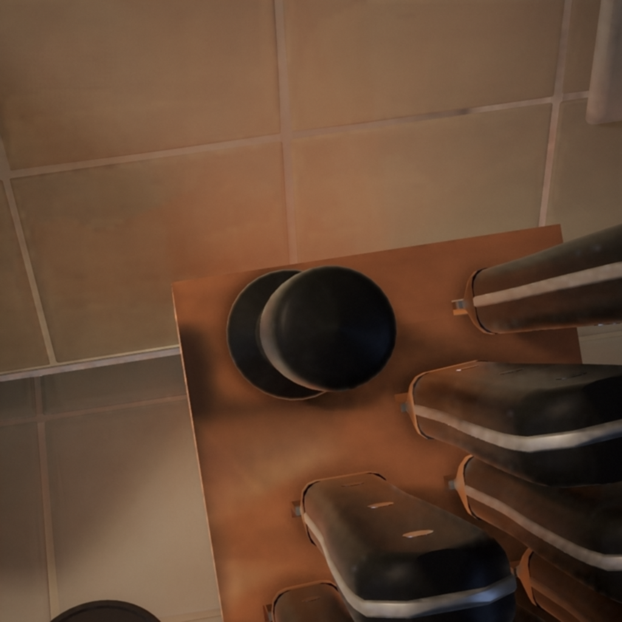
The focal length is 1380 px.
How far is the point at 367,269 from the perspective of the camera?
346mm

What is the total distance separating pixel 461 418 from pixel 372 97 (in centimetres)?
29.3

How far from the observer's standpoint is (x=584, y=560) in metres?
0.23

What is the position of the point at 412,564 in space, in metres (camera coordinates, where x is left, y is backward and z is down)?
(-0.015, -0.207, 0.038)

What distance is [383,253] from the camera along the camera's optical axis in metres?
0.35

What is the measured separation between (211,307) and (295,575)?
2.73 inches

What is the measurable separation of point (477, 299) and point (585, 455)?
0.12 meters

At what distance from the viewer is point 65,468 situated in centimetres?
58.2

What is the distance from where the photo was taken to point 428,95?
0.55 m

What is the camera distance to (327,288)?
0.24 metres

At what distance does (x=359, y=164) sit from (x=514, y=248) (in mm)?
224

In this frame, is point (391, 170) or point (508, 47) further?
point (391, 170)

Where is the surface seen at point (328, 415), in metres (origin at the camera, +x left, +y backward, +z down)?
(-0.004, -0.344, 0.026)

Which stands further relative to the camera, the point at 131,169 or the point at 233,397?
the point at 131,169

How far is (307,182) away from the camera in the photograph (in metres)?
0.57

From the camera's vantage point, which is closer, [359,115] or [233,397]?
[233,397]

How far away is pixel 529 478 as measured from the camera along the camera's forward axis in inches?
8.82
